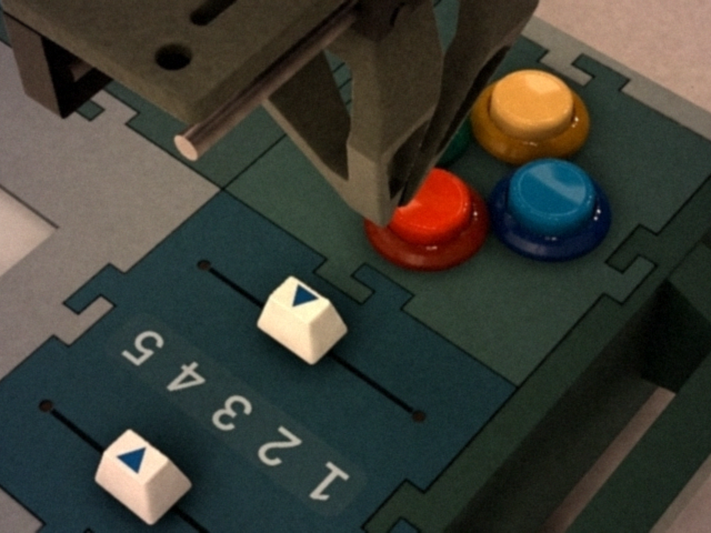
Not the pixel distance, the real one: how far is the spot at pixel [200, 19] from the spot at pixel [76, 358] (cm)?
15.3 centimetres.
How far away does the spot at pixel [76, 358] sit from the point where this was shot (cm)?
37.2 centimetres.
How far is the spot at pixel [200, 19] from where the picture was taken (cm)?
24.0 centimetres.
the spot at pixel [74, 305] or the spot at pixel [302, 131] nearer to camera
The spot at pixel [302, 131].
